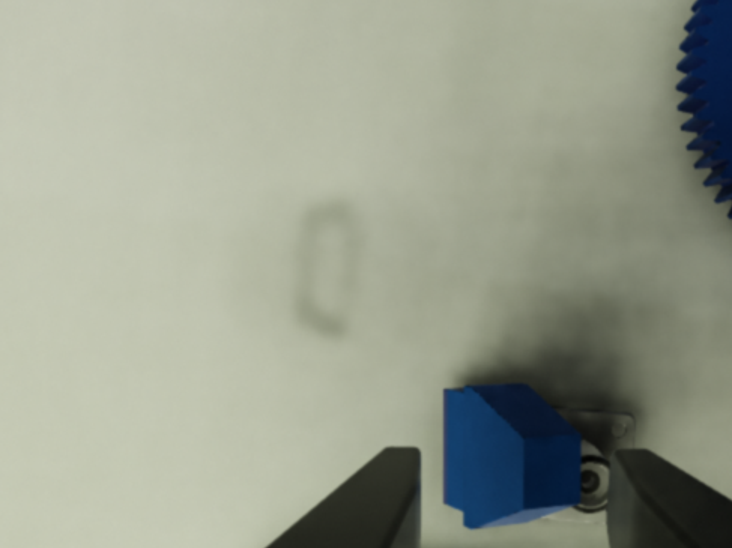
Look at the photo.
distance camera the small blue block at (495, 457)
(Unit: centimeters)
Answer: ~13.1 cm
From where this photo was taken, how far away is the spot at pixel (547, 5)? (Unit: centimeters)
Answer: ~15.2 cm
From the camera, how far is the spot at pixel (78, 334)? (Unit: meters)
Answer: ~0.157 m
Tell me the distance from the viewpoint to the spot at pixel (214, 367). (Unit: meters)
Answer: ~0.155 m
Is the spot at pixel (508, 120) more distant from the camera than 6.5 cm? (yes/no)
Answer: yes
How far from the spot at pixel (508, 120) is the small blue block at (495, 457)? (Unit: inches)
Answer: ~2.1 in
